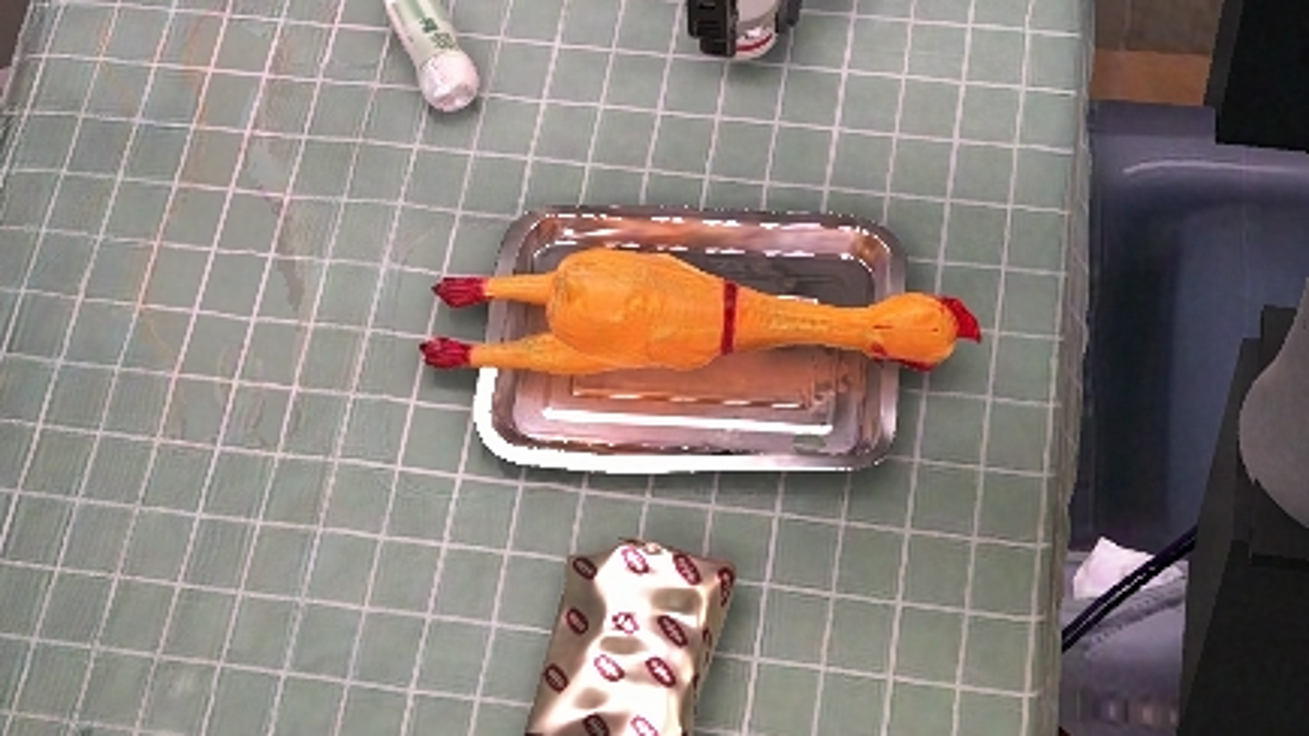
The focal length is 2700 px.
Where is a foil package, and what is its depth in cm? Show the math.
Position in the image: (637, 656)
Edge pixels: (543, 666), (699, 698)
Span in pixels = √((699 - 543)² + (698 - 666)²) = 159 px
Physical span ≈ 9.2 cm
Depth = focal length × physical span / span in pixels = 2700 × 9.2 / 159 = 156.2 cm
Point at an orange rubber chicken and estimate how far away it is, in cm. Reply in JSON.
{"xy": [598, 294], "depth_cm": 160.3}
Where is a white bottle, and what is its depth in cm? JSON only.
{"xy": [456, 82], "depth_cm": 176.3}
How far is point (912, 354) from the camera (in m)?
1.62
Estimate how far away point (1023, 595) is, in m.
1.56
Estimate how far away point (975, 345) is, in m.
1.66
